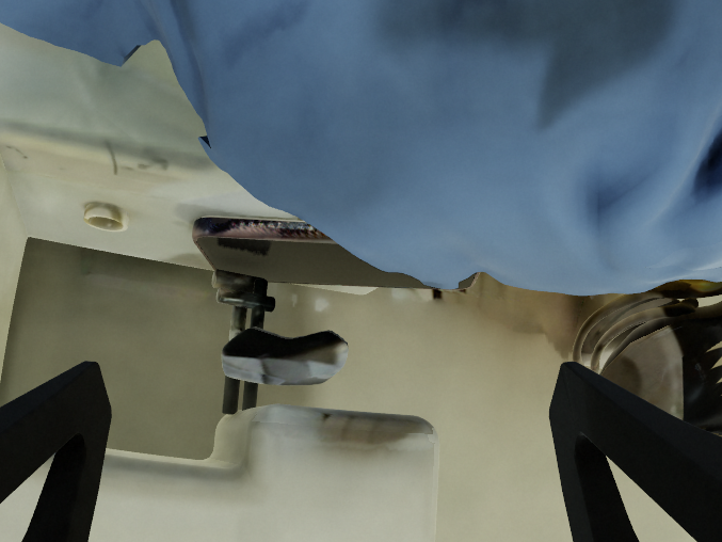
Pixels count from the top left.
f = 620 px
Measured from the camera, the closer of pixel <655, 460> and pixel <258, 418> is pixel <655, 460>.
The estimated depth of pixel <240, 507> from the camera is 23.3 centimeters.
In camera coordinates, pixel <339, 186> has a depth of 17.5 centimeters.
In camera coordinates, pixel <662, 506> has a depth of 7.6 centimeters.
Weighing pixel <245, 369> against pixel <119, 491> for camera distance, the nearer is pixel <119, 491>.
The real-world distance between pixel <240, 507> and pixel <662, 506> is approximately 19.1 centimeters.
